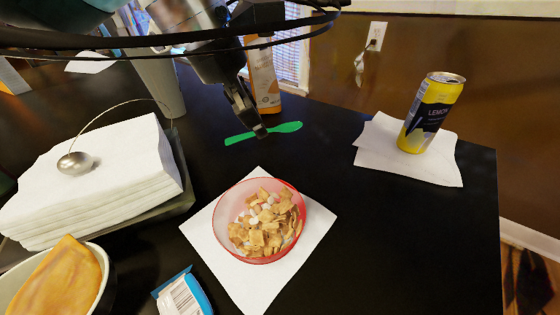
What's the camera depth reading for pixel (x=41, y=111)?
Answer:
23.5 in
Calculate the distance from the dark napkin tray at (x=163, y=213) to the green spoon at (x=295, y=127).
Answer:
10.5 in
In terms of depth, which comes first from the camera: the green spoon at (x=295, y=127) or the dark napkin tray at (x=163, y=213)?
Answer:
The dark napkin tray
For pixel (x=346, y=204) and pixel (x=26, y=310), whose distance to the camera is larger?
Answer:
Pixel (x=346, y=204)
